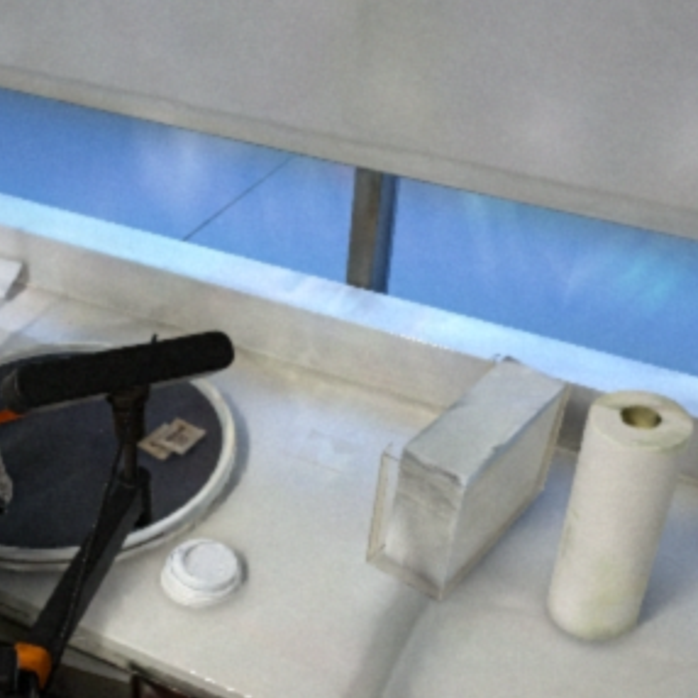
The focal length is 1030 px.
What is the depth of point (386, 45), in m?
1.343
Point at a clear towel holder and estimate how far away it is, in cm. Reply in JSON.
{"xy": [411, 543], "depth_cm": 119.2}
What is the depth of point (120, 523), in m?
0.748
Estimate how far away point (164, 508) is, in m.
1.295
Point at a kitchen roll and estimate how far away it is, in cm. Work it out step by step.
Pixel: (616, 460)
Edge pixels: (569, 501), (663, 529)
Size in pixels = sqrt((663 - 569)**2 + (529 - 501)**2) = 98 px
True size ~ 10.0 cm
Depth = focal length * true size / size in pixels = 1030 * 10.0 / 98 = 105.1 cm
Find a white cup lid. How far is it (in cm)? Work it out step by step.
Pixel: (215, 574)
Edge pixels: (161, 573), (241, 573)
Size in pixels = 241 - 161 = 80 px
True size ~ 9.5 cm
Depth = focal length * true size / size in pixels = 1030 * 9.5 / 80 = 122.3 cm
